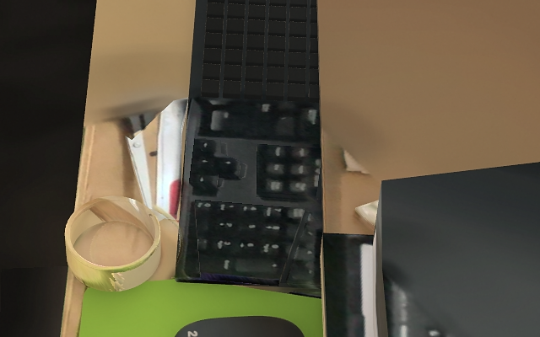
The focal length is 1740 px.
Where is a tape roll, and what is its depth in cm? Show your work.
Position in the image: (142, 213)
Edge pixels: (65, 243), (160, 243)
Apparent size = 160 − 65 = 95 px
Actual size ≈ 7.6 cm
Distance = focal length × actual size ÷ apparent size = 1740 × 7.6 ÷ 95 = 139.2 cm
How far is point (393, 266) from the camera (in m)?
1.273
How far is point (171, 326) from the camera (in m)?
1.392
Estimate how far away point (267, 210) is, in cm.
145.2
